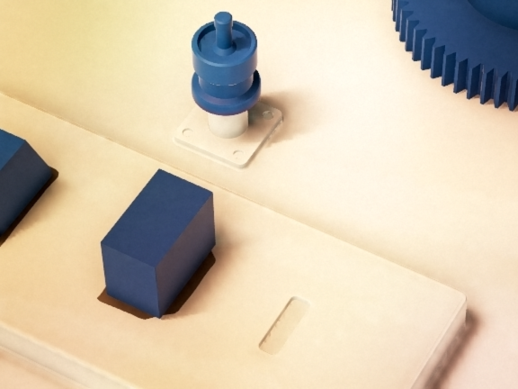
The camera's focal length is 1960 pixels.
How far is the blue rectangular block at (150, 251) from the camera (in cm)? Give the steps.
Actual span: about 2.7 cm
Endpoints: (116, 298), (200, 186)
Span in pixels = sqrt((200 - 116)^2 + (298 - 186)^2) = 140 px
Depth = focal length * actual span / span in pixels = 1960 * 2.7 / 140 = 37.8 cm
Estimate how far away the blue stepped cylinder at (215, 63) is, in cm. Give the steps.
Actual span: about 1.3 cm
Endpoints: (193, 65), (257, 61)
Span in pixels = sqrt((257 - 193)^2 + (65 - 61)^2) = 64 px
Depth = focal length * actual span / span in pixels = 1960 * 1.3 / 64 = 39.8 cm
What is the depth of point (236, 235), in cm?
38.6
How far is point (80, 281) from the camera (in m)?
0.378
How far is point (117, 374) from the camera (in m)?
0.364
